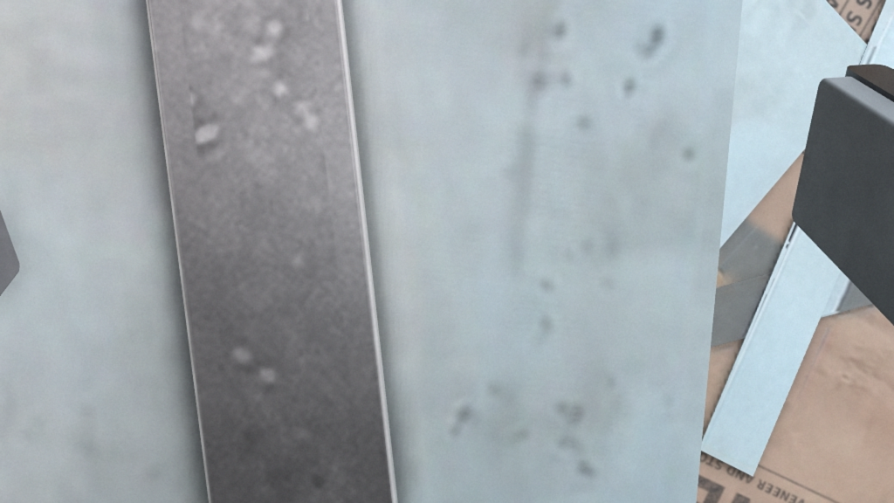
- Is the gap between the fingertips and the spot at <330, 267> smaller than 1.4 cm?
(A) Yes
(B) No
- B
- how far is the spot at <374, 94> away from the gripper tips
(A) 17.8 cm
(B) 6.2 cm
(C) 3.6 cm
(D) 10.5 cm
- C
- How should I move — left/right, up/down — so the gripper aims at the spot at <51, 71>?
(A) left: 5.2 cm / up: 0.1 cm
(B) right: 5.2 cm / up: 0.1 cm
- A
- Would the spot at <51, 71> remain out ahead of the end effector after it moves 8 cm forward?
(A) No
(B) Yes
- A
